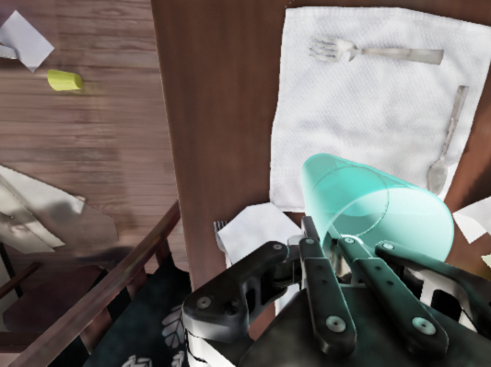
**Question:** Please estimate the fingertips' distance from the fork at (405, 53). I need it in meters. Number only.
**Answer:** 0.270

